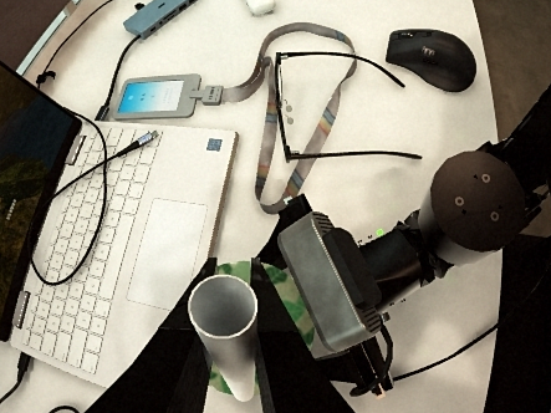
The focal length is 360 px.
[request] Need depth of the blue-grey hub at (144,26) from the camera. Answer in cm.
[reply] 47.3 centimeters
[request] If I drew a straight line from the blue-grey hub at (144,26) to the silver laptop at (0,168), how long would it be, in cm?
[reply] 29.9 centimeters
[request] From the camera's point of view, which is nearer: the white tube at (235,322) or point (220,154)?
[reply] the white tube at (235,322)
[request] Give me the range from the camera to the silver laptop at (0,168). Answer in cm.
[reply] 31.7 centimeters
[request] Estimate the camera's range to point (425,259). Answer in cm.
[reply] 25.4 centimeters
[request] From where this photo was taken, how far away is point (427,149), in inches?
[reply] 14.9 inches
